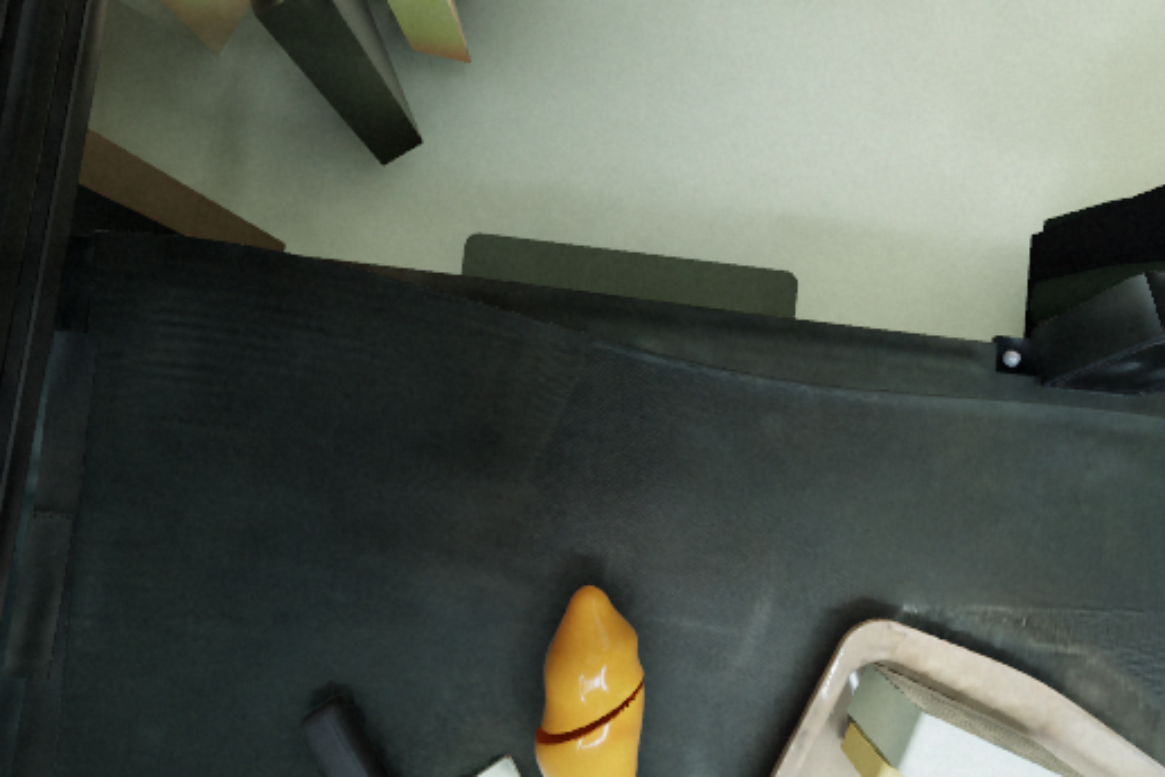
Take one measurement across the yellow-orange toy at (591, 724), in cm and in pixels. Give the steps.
Physical span ≈ 3.2 cm
Endpoints: (543, 719), (639, 729)
Span in the image = √((639 - 543)² + (729 - 719)²) = 97 px
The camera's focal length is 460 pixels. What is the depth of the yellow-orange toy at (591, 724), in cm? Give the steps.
Distance from the camera = focal length × physical span / span in the image = 460 × 3.2 / 97 = 15.2 cm
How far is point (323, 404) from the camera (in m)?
0.18
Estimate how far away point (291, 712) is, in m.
0.18
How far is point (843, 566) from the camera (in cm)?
18.8
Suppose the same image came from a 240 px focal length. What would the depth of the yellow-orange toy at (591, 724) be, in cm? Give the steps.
Distance from the camera = focal length × physical span / span in the image = 240 × 3.2 / 97 = 7.9 cm
